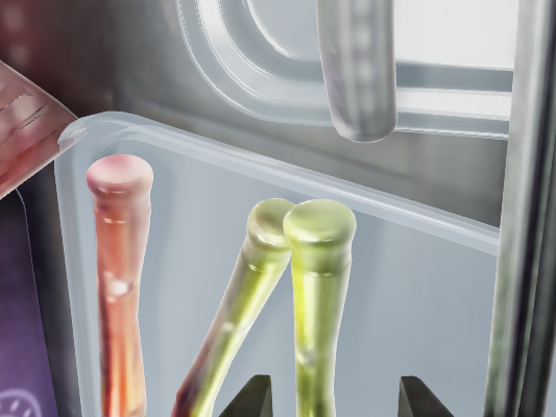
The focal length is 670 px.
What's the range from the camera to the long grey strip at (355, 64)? 79 millimetres
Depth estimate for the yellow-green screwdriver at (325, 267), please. 97 millimetres
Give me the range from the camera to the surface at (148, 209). 121 millimetres
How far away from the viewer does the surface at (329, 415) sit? 121 millimetres
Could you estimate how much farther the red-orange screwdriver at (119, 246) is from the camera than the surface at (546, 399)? 25 millimetres
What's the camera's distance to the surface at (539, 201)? 78 millimetres
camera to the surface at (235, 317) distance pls 117 millimetres
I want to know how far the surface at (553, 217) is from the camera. 80 millimetres
